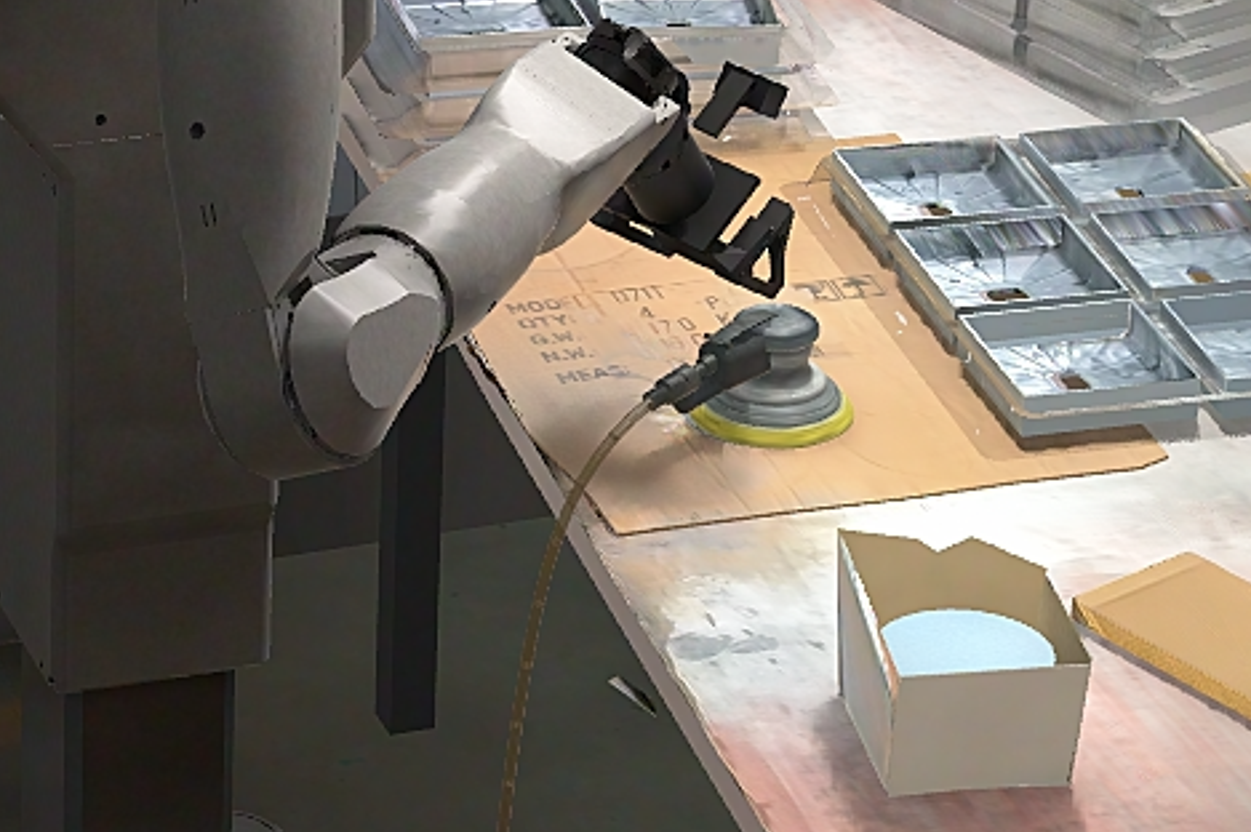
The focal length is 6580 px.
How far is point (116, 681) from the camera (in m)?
4.48
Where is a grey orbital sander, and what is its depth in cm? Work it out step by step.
Location: (729, 377)
Edges: (718, 330), (766, 447)
Span in the image = sqrt((766 - 718)^2 + (447 - 330)^2) = 126 px
Actual span: about 8.8 cm
Depth = focal length * actual span / span in the image = 6580 * 8.8 / 126 = 459.6 cm
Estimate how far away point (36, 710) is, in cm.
458.5
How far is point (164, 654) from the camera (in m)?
4.49
